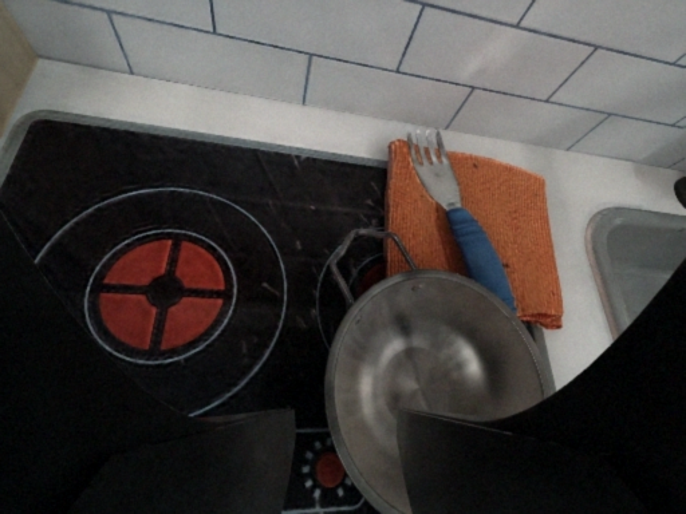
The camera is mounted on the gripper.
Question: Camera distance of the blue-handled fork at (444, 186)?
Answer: It's roughly 19.8 cm from the lens.

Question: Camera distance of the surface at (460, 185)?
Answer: It's roughly 20.3 cm from the lens.

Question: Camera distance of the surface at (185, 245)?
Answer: It's roughly 16.1 cm from the lens.

